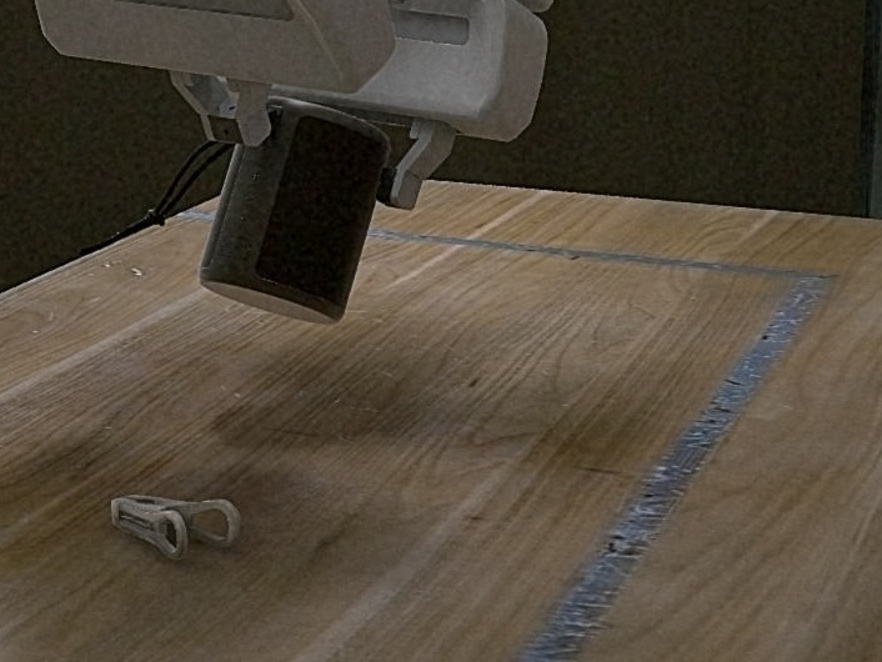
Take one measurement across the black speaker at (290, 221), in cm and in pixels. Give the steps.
True size ≈ 11.5 cm
Endpoints: (265, 311), (324, 106)
Apparent size = √((324 − 265)² + (311 − 106)²) = 213 px
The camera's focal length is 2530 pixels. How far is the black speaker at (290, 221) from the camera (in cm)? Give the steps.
Distance from the camera = focal length × true size ÷ apparent size = 2530 × 11.5 ÷ 213 = 136.6 cm
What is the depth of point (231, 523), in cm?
110.9
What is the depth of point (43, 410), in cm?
133.2
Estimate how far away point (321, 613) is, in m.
1.035
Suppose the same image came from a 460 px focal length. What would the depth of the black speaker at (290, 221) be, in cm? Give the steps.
Distance from the camera = focal length × true size ÷ apparent size = 460 × 11.5 ÷ 213 = 24.8 cm
